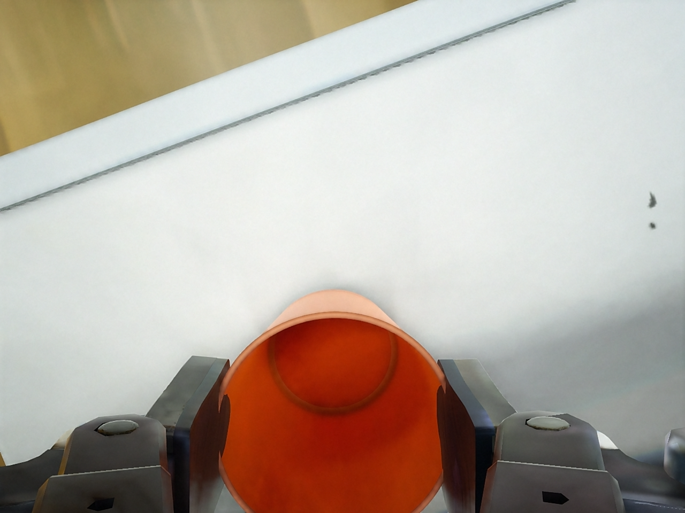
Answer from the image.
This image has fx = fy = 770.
How far into the scene is the orange cup @ [327, 400], counting from the camera?
18.1 centimetres
What is the distance between the spot at [391, 308] and the spot at [325, 406], measured point to point?
2.8 centimetres
What's the camera's distance to the spot at [325, 406]?
18.1 centimetres
